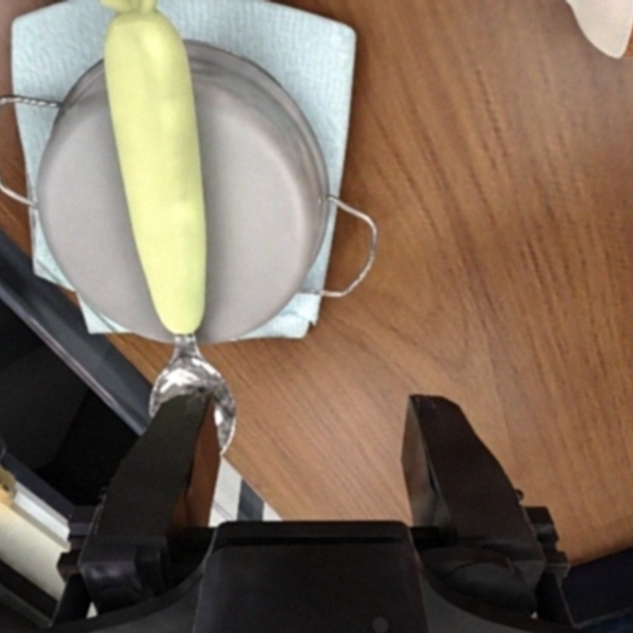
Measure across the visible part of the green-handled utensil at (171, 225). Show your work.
Actual span ≈ 2.0 cm
Edge pixels: (133, 230), (205, 221)
Apparent span = √((205 - 133)² + (230 - 221)²) = 73 px
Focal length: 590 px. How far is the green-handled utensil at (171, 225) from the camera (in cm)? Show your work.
Distance = focal length × actual span / apparent span = 590 × 2.0 / 73 = 16.2 cm
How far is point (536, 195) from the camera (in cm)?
22.0
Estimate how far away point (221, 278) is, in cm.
19.4
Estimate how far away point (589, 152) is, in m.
0.210
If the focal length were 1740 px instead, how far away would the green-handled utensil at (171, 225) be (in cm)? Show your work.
Distance = focal length × actual span / apparent span = 1740 × 2.0 / 73 = 47.7 cm
